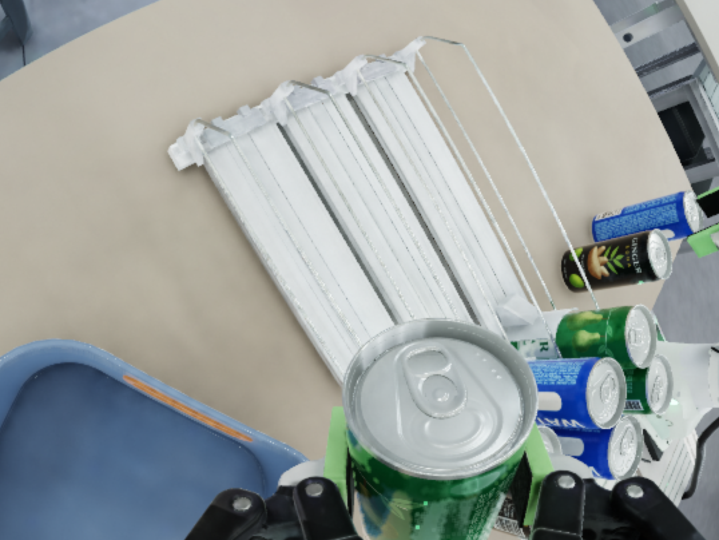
Depth to the black beverage can at pixel (616,254), please. I need it in centimeters. Leave out the unit.
46.0
Tell me how far into the scene the green can at pixel (441,429) sits, measured from the camera. I need it in centimeters. Leave out the unit.
12.1
Does the surface at (313,413) or the surface at (718,28) sit farther from the camera?
surface at (718,28)
For this image, is the surface at (266,7) less than 69 cm away from the camera? (yes/no)
yes
Can you see whether the surface at (337,280) or the surface at (409,439) is farther from the camera?
surface at (337,280)
Looking at this photo, what's the depth of the surface at (559,408), in centimeters? Leave out the unit.
32.7
What is the distance between the camera and the surface at (126,134), in centimeters? Leave out the unit.
32.7
